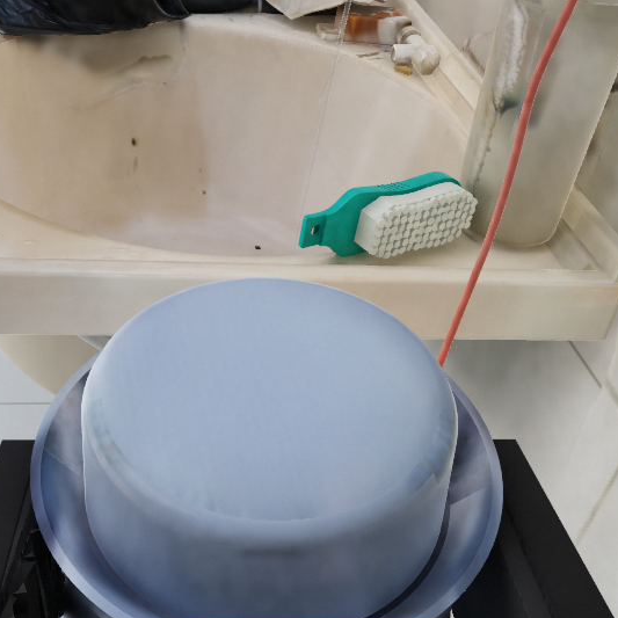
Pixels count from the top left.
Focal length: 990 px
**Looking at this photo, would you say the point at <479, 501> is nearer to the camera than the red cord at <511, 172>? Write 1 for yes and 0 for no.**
1

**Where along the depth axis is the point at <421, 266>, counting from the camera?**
Somewhere near 70.3 centimetres.

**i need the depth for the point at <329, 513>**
Close to 12.0 centimetres.

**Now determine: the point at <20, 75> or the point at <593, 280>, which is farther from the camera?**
The point at <20, 75> is more distant.

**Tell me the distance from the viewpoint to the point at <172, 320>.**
The depth is 14.5 centimetres.

